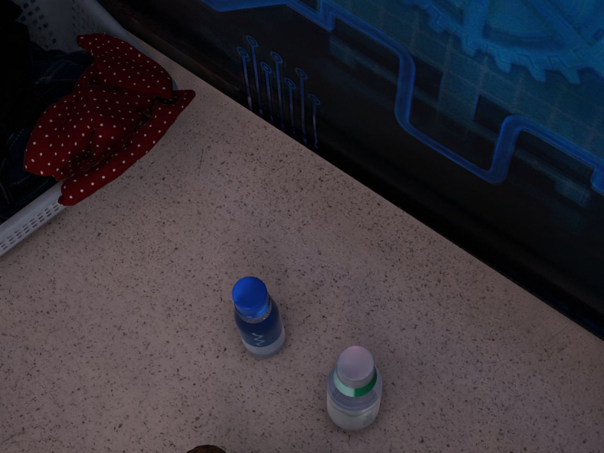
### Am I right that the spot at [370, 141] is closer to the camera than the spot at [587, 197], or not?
Nope

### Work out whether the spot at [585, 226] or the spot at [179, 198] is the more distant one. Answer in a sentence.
Between the spot at [585, 226] and the spot at [179, 198], the more distant from the lens is the spot at [179, 198].

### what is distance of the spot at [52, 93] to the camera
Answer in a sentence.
In camera coordinates, the spot at [52, 93] has a depth of 4.2 feet.

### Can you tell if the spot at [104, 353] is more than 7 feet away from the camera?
Nope

